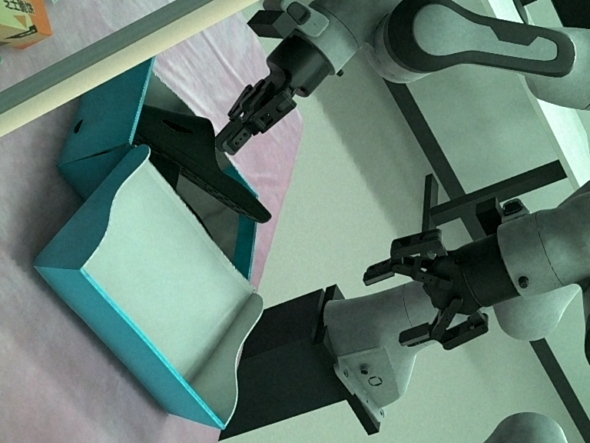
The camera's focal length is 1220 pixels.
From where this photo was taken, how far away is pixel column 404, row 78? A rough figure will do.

About 1.6 m.

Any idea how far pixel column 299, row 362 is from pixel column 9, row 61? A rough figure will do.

About 0.8 m.

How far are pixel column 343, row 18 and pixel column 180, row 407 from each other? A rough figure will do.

About 0.5 m.

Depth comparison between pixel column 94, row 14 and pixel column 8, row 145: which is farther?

Pixel column 94, row 14.

